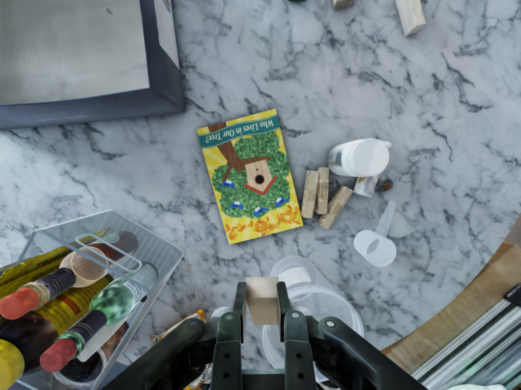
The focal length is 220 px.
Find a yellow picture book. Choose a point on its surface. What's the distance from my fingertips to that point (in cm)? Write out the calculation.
Where the fingertips would meet: pixel (262, 293), depth ≈ 17.2 cm
Yellow picture book: pixel (260, 188), depth ≈ 36.5 cm
Forward = object depth − fingertip depth = 36.5 − 17.2 = 19.3 cm
Right of the fingertips ≈ -0.2 cm
Down from the fingertips ≈ -8.6 cm
Straight-line distance = √(forward² + right² + down²) = √(19.3² + (-0.2)² + (-8.6)²) = 21.1 cm
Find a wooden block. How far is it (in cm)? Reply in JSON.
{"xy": [259, 301], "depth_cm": 16.4}
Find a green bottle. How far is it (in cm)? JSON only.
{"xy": [122, 296], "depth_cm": 29.1}
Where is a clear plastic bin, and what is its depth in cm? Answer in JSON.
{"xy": [127, 232], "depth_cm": 34.1}
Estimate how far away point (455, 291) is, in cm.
40.1
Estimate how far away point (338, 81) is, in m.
0.354
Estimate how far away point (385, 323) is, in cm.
40.8
